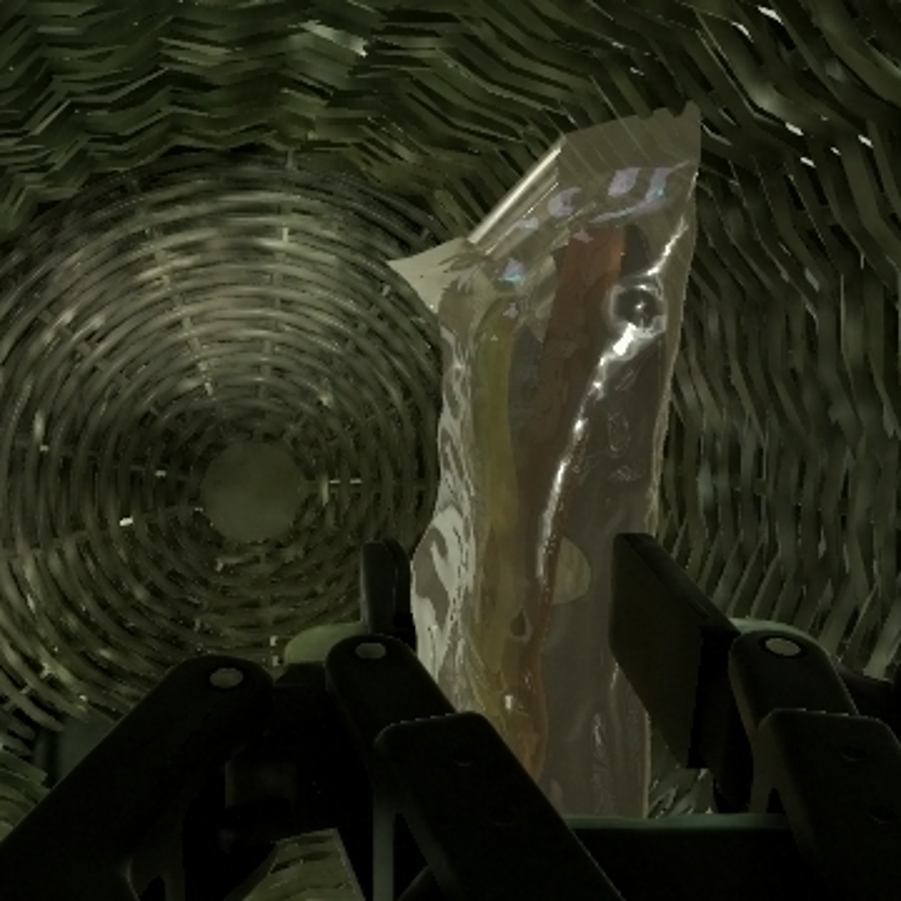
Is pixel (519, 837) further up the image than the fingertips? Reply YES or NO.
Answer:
NO
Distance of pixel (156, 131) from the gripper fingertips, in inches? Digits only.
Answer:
5.1
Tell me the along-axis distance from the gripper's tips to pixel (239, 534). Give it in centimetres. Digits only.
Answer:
8.1
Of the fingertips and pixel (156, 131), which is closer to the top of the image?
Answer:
pixel (156, 131)
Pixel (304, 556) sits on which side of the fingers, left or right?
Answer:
left
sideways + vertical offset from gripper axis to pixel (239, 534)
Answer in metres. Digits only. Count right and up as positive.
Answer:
-0.053, -0.023
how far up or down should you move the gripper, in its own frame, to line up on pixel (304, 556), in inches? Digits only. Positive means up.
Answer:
-1.2
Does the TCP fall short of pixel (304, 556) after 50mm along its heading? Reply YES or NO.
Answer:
YES
